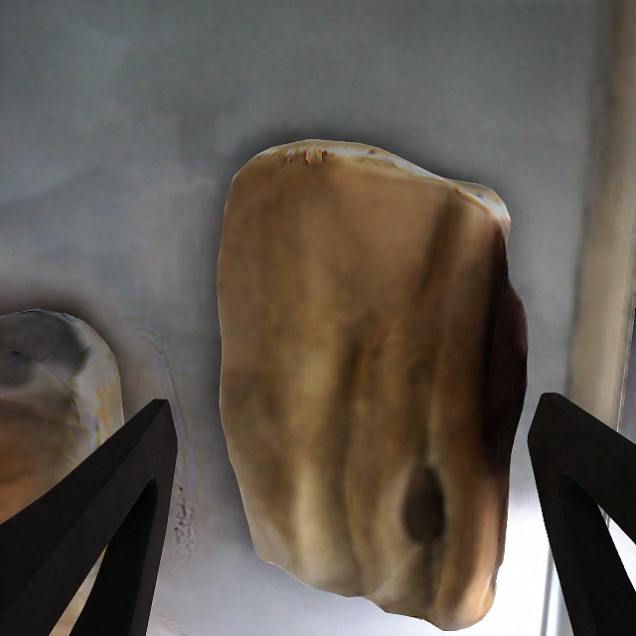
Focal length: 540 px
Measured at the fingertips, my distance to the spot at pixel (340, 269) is three centimetres.
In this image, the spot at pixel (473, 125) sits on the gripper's right.
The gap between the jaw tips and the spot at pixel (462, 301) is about three centimetres.
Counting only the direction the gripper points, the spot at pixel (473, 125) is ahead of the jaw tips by five centimetres.
